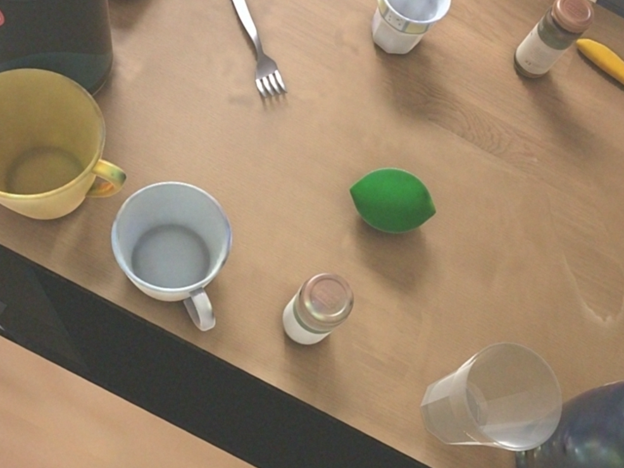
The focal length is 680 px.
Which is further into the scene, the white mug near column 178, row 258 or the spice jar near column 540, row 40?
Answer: The spice jar
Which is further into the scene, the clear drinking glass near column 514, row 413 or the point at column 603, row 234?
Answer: The point at column 603, row 234
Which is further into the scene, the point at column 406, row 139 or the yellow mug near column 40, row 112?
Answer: The point at column 406, row 139
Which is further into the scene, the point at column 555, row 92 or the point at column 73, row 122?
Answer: The point at column 555, row 92
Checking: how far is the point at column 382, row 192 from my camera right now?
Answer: 70 centimeters
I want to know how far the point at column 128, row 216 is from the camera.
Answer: 63 centimeters
